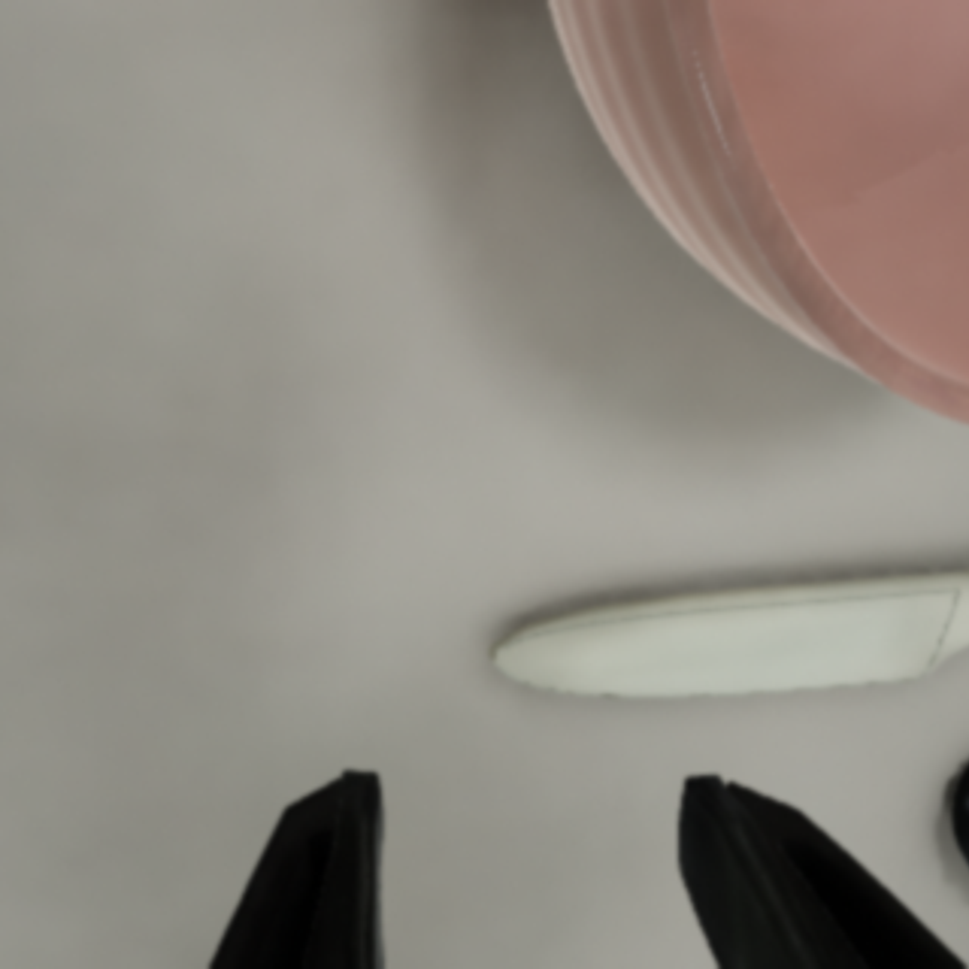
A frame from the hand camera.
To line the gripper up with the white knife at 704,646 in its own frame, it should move 5.3 cm right and 4.4 cm down.
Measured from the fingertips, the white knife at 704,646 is 12.7 cm away.
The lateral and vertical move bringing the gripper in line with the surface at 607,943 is 4.1 cm right and 13.2 cm down.
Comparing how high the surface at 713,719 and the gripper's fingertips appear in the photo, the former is higher.
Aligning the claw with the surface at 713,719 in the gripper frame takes 6.2 cm right and 7.0 cm down.
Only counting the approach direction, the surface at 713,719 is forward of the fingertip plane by 11.7 cm.
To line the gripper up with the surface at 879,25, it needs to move 7.0 cm right.
